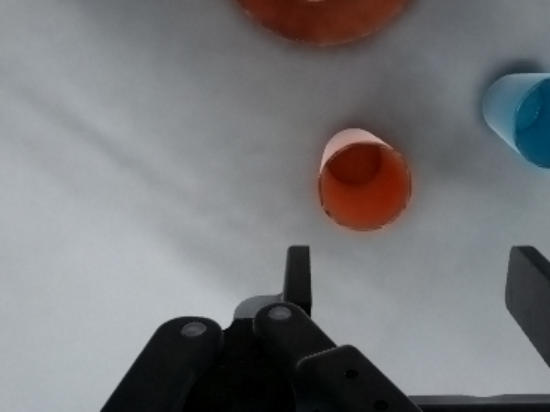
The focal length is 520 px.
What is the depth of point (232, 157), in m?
0.272
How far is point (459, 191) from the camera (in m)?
0.283
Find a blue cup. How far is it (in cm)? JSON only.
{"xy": [547, 135], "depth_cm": 25.4}
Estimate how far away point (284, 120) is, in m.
0.268
